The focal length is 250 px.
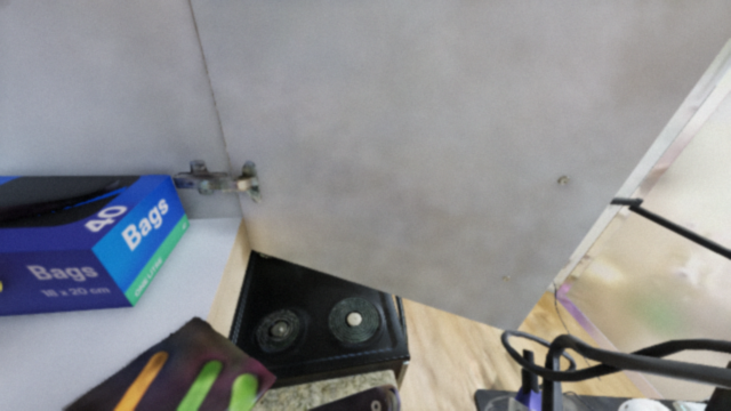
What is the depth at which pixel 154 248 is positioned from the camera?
28.6cm

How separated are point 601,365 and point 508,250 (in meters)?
0.178

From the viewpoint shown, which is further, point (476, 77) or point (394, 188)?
point (394, 188)

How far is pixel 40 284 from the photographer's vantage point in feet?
0.730

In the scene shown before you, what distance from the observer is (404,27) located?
7.84 inches

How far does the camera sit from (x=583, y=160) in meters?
0.208

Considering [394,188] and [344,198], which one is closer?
[394,188]

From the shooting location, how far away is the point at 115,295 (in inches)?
9.50

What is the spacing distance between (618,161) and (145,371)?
40.8cm

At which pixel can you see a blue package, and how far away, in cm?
(71, 217), 23.8 cm

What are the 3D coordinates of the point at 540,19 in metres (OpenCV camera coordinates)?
(0.120, -0.127, 0.173)

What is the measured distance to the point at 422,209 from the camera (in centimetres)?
27.9

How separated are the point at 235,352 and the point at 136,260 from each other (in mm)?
144

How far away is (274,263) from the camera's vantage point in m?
1.099

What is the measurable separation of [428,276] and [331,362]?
2.040ft

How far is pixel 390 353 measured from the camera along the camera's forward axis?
81.1 cm

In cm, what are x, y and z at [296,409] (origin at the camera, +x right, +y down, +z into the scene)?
(-19.6, 57.9, 72.2)

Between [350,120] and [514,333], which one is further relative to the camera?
[350,120]
